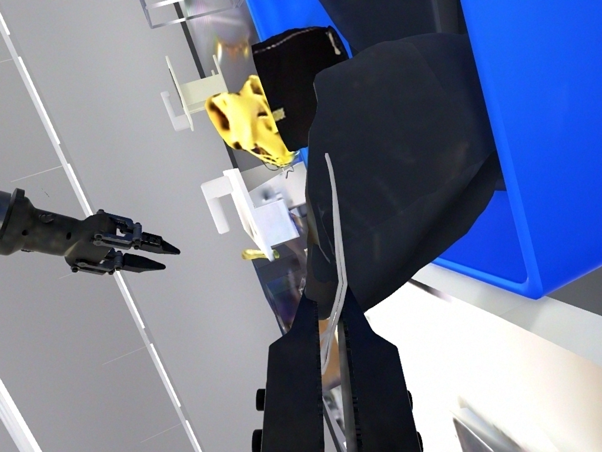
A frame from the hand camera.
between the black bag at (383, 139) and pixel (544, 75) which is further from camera Pixel (544, 75)
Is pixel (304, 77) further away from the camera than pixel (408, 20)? Yes
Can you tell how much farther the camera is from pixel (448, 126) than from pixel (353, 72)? 4.5 centimetres
